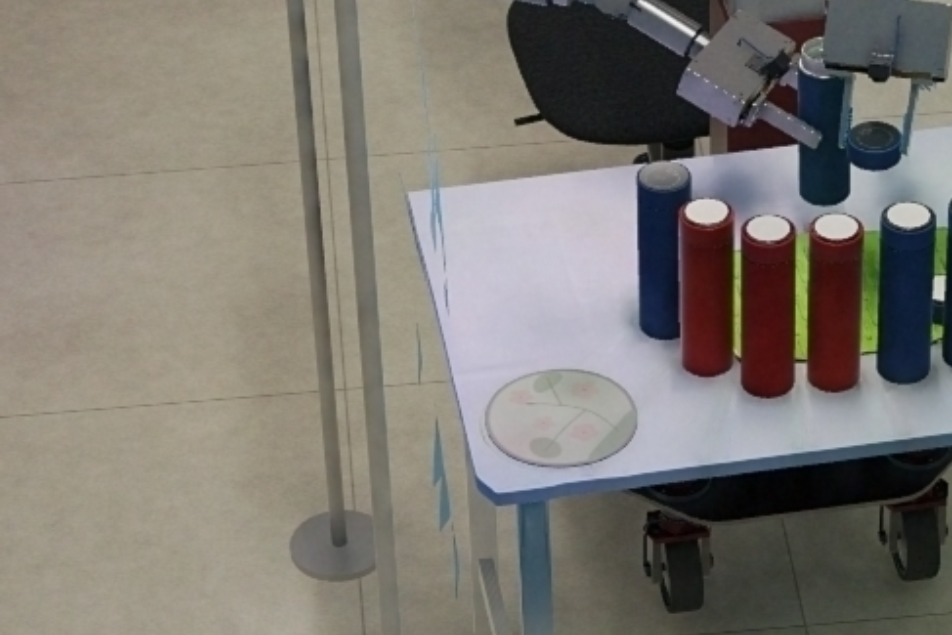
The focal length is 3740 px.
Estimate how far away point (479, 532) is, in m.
4.94
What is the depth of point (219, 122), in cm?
611.9
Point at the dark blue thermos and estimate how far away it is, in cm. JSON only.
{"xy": [904, 337], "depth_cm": 430.3}
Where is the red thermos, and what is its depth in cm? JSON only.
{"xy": [698, 292], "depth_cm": 428.9}
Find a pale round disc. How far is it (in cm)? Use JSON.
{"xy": [560, 399], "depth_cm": 433.0}
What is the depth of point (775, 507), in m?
4.96
